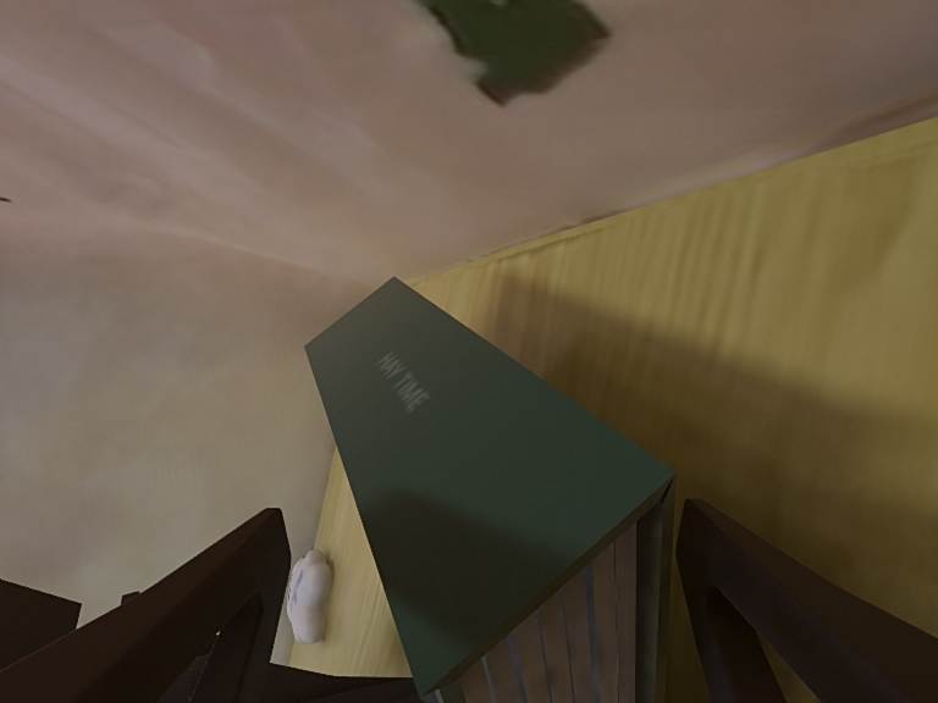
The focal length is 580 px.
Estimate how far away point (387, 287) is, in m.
0.23
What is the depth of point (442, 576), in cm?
9.1
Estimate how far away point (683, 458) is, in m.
0.14
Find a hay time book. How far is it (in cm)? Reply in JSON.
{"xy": [548, 542], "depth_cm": 8.4}
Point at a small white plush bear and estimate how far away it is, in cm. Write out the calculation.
Location: (310, 619)
Endpoints: (302, 642), (314, 549)
Size in pixels = sqrt((314 - 302)^2 + (642 - 549)^2) = 94 px
Real size: about 6.1 cm
Distance = focal length * real size / size in pixels = 580 * 6.1 / 94 = 37.6 cm
